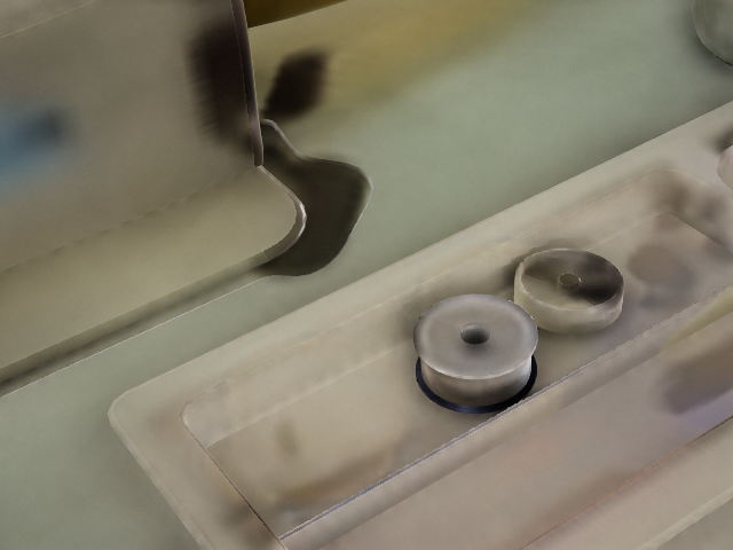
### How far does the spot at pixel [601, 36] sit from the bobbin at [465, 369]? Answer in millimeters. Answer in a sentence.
The straight-line distance between the bobbin at [465, 369] and the spot at pixel [601, 36] is 143 millimetres.

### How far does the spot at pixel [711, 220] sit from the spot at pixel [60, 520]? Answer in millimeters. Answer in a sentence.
The straight-line distance between the spot at pixel [60, 520] and the spot at pixel [711, 220] is 163 millimetres.

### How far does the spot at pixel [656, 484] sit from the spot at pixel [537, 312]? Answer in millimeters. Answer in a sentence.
The straight-line distance between the spot at pixel [537, 312] and the spot at pixel [656, 484] is 59 millimetres.

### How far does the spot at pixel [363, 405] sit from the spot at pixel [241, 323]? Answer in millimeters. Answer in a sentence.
The straight-line distance between the spot at pixel [241, 323] and the spot at pixel [363, 405] is 32 millimetres.

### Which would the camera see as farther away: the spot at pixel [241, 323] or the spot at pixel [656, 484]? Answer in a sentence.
Seen from the camera, of the spot at pixel [241, 323] and the spot at pixel [656, 484] the further one is the spot at pixel [241, 323].

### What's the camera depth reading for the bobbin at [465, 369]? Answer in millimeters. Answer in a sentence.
From where the picture was taken, the bobbin at [465, 369] is about 248 millimetres away.

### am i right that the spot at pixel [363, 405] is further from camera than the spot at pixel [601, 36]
no

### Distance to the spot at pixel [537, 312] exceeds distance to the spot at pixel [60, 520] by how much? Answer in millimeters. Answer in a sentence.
The additional distance from the camera to the spot at pixel [537, 312], beyond the spot at pixel [60, 520], is 44 millimetres.

